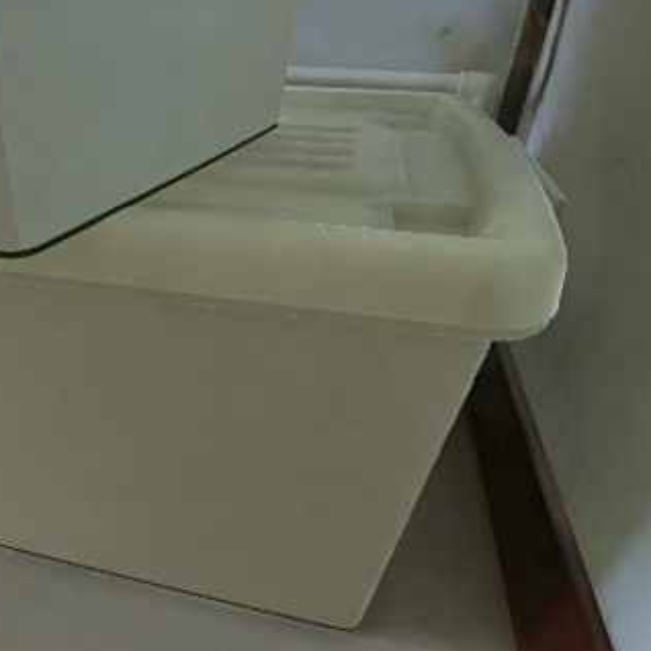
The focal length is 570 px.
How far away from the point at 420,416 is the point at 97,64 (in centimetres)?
25.9

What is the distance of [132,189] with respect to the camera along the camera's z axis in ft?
0.976

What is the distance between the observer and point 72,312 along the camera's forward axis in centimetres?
33.2

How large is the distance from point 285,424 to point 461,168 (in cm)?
23.6

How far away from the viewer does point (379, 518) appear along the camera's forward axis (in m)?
0.421

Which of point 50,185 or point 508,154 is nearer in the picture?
point 50,185

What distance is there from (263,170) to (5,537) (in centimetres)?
42.4

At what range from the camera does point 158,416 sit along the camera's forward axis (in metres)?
0.381

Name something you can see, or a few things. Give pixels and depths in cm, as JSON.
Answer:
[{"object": "cream storage box", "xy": [316, 482], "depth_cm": 40.5}]

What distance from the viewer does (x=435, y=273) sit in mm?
281

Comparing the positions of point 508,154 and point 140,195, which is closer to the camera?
point 140,195

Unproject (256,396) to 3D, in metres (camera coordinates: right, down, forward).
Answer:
(-0.047, 0.044, 0.361)

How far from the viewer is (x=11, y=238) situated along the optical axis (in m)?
0.230

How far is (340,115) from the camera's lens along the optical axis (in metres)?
0.597

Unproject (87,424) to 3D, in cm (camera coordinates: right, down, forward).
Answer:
(-17.7, 7.4, 39.4)

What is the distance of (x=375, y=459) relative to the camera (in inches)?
15.17

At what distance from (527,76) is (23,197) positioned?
641 millimetres
